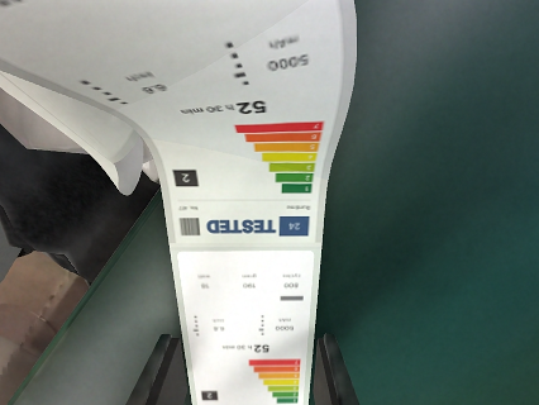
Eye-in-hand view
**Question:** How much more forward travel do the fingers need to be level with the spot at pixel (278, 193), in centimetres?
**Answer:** 0.6 centimetres.

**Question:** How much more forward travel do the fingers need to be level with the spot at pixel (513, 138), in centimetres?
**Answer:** 1.2 centimetres.

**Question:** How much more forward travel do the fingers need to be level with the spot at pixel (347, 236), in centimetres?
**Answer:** 1.2 centimetres.

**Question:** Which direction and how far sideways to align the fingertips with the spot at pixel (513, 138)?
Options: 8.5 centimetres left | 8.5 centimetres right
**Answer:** 8.5 centimetres right

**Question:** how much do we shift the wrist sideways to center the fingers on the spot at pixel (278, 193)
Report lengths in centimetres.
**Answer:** 1.1 centimetres right.

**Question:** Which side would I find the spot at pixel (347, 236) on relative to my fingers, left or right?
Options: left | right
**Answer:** right

